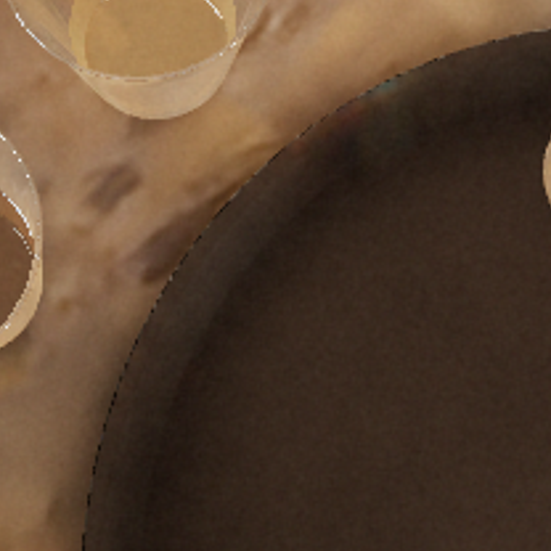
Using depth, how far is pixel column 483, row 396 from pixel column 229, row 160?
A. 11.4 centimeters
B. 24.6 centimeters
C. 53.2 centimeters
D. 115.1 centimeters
A. 11.4 centimeters
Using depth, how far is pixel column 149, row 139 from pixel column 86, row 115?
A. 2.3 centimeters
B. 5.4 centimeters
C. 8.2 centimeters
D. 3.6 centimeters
A. 2.3 centimeters
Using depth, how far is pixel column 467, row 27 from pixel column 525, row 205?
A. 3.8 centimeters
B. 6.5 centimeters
B. 6.5 centimeters
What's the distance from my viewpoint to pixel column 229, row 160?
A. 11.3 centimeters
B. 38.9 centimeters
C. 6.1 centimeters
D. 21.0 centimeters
B. 38.9 centimeters
